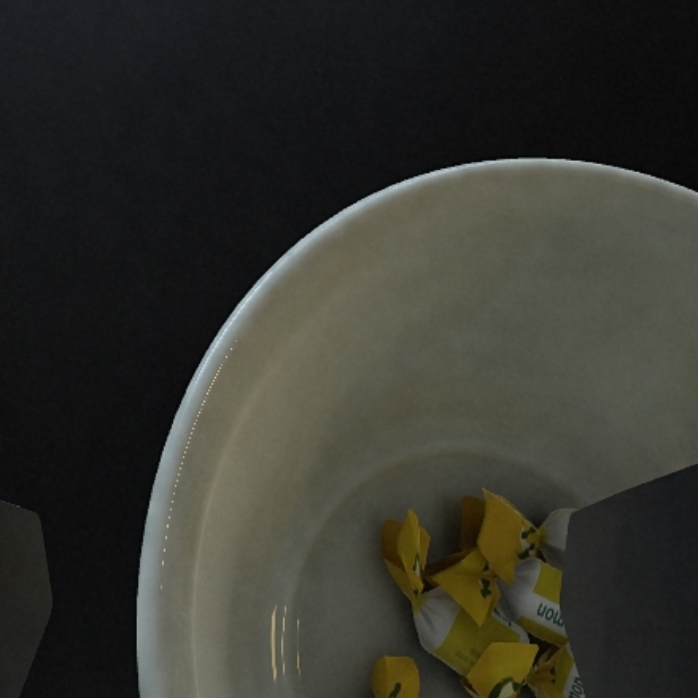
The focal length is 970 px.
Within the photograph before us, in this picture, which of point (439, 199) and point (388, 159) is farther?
point (388, 159)

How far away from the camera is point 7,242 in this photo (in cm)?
23.0

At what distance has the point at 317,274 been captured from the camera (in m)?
0.161

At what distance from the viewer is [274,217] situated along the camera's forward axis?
25.5cm

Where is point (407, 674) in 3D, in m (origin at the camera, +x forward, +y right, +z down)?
(0.202, 0.012, 0.067)

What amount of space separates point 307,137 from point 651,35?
13.7 centimetres

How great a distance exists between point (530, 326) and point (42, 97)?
0.452 ft

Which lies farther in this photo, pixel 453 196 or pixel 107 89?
pixel 107 89

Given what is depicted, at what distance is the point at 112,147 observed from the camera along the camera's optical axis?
0.248 metres

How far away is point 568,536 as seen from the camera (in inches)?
3.69

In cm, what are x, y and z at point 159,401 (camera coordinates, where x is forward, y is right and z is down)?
(22.7, -4.4, 1.2)

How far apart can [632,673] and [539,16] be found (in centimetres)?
27.6

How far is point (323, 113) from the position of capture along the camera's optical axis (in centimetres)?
27.3

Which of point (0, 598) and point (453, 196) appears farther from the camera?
point (453, 196)

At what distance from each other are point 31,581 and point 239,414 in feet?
0.225

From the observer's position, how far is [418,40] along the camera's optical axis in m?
0.294

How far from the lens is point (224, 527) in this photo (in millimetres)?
179

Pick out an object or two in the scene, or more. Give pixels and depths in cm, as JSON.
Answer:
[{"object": "yellow wrapped candy", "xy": [476, 585], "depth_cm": 20.8}]
